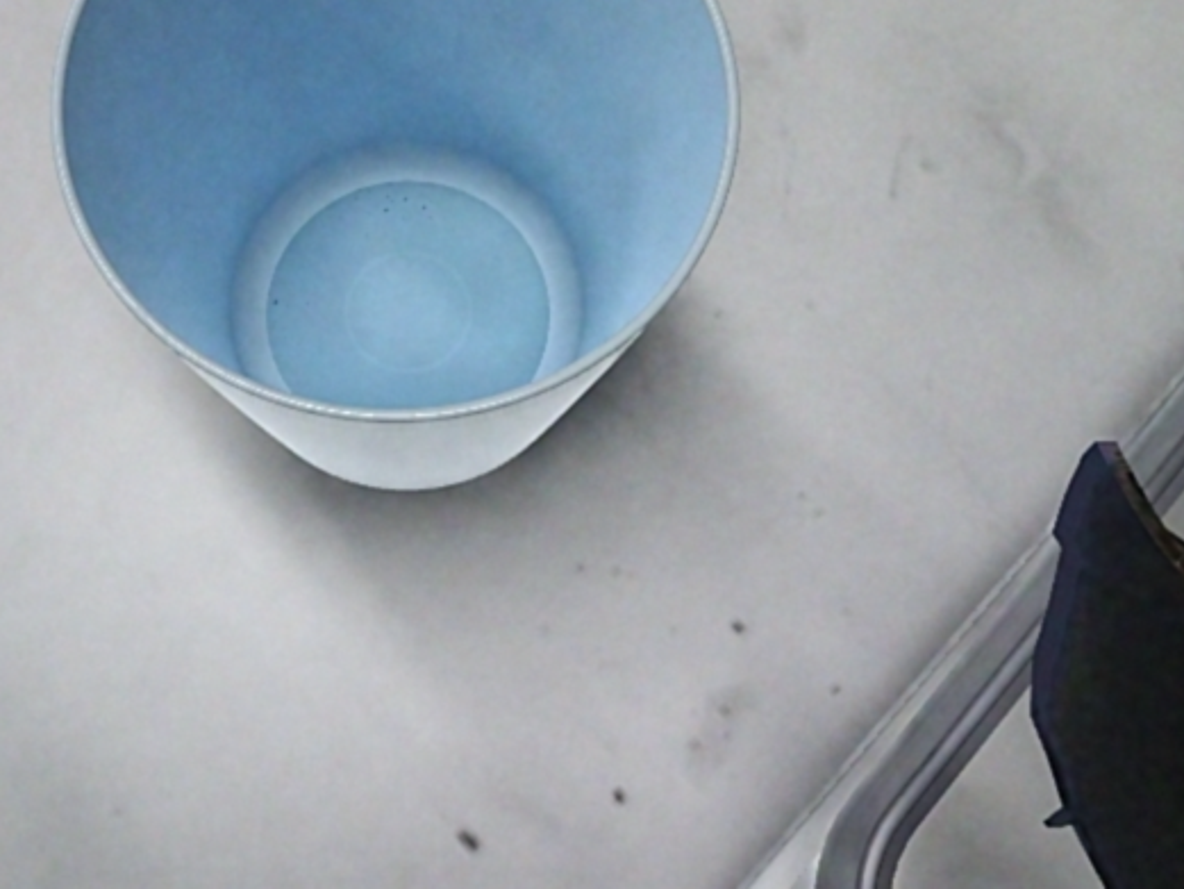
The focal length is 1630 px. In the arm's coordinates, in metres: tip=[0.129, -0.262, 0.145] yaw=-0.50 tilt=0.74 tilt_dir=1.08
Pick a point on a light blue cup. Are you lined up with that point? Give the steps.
Light blue cup: pixel (446, 203)
Where the gripper would land, going straight down: (414, 715)
Gap right in the picture ≈ 0.005 m
Gap up in the picture ≈ 0.079 m
Picture right, in the arm's axes = (cos(yaw), sin(yaw)) = (cos(-0.50), sin(-0.50)) = (0.878, -0.479)
Picture up, in the arm's axes = (-sin(yaw), cos(yaw)) = (0.479, 0.878)
Move = gap right × picture right + gap up × picture up = 0.005 × (0.878, -0.479) + 0.079 × (0.479, 0.878) = (0.042, 0.067) m
Goal = tip + move = (0.129, -0.262) + (0.042, 0.067) = (0.171, -0.195) m
Distance to move = √(0.042² + 0.067²) = 0.079 m
Lined up (within 0.02 m)? 0.079 ≥ 0.02, so no
